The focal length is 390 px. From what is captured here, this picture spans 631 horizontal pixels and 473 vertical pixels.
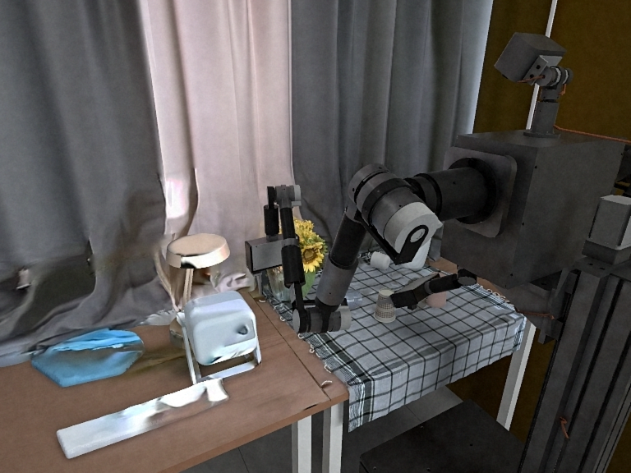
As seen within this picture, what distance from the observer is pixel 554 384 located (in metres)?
0.803

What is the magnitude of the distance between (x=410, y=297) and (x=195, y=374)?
0.628 meters

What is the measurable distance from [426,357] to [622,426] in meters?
0.451

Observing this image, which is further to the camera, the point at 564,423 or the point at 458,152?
the point at 564,423

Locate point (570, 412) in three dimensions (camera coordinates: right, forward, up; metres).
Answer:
(0.534, 0.814, -0.369)

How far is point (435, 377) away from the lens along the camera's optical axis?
1171mm

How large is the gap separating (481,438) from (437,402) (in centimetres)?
65.5

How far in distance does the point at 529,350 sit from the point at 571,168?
103.7 centimetres

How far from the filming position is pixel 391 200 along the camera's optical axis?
0.617 metres

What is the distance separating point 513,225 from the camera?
0.734 m

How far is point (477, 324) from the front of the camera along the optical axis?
1275 millimetres

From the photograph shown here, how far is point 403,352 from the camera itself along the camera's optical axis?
1.138 metres

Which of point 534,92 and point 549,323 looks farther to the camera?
point 534,92

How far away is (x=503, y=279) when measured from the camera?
30.49 inches

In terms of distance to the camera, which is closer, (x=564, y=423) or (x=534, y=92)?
(x=564, y=423)

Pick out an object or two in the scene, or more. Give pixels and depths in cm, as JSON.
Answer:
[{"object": "white rounded box", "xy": [235, 332], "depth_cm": 98.6}, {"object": "long white slab", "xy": [87, 430], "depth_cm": 85.4}, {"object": "blue cloth", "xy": [95, 347], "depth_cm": 112.1}]

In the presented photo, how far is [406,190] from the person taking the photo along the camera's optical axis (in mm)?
634

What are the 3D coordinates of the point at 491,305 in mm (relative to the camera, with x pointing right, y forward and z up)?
(627, 1382, -244)
